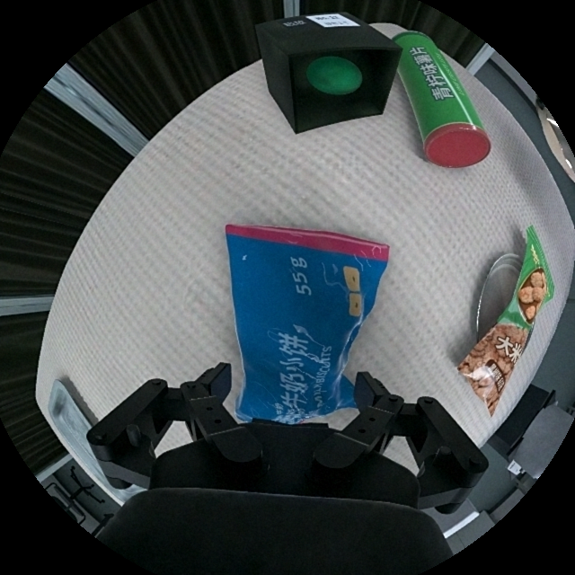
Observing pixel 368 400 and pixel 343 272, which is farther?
pixel 343 272

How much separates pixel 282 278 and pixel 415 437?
12.5 centimetres

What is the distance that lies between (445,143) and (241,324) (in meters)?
0.238

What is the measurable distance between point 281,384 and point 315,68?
11.35 inches

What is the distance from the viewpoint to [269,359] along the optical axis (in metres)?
0.145

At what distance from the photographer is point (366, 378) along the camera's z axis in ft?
0.389

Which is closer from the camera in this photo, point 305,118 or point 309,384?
point 309,384

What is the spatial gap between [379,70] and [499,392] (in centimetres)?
35.0

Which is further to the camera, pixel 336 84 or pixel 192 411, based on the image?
pixel 336 84

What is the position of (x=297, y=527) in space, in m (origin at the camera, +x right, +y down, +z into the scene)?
(0.001, 0.029, 0.014)

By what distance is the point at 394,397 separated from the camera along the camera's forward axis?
0.088 meters

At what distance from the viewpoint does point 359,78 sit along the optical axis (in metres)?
0.139

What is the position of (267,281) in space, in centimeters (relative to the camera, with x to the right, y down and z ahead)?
(-1.4, -0.4, 14.8)

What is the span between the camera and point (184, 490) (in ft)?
0.067

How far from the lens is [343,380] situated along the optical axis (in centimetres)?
17.1

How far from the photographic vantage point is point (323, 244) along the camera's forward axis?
15.9cm

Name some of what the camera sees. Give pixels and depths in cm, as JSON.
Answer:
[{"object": "green brown snack packet", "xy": [503, 340], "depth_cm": 13.0}, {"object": "green ball", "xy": [332, 81], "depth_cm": 14.0}, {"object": "blue snack bag", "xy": [288, 376], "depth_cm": 14.0}, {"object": "green chip can", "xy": [435, 90], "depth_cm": 10.7}]

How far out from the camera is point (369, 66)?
0.126m
